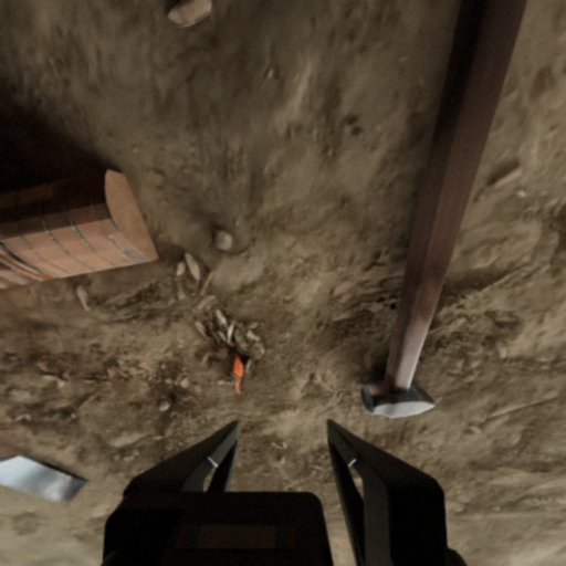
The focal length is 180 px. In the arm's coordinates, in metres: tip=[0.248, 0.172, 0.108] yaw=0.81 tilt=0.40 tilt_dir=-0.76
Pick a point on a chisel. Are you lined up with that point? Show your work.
Chisel: at (45, 482)
Going straight down, the gripper lands at: (283, 357)
Error right in the image ~ -0.341 m
Error up in the image ~ -0.203 m
Image right, in the arm's axes = (cos(yaw), sin(yaw)) = (cos(0.81), sin(0.81)) = (0.689, 0.724)
Image up, in the arm's axes = (-sin(yaw), cos(yaw)) = (-0.724, 0.689)
Move = error right * image right + error up * image up = -0.341 * (0.689, 0.724) + (-0.203) * (-0.724, 0.689) = (-0.088, -0.387) m
Target = tip + move = (0.248, 0.172) + (-0.088, -0.387) = (0.160, -0.215) m
Length of the move = sqrt((-0.088)**2 + (-0.387)**2) = 0.397 m
Lined up (within 0.02 m)? 0.397 >= 0.02, so no
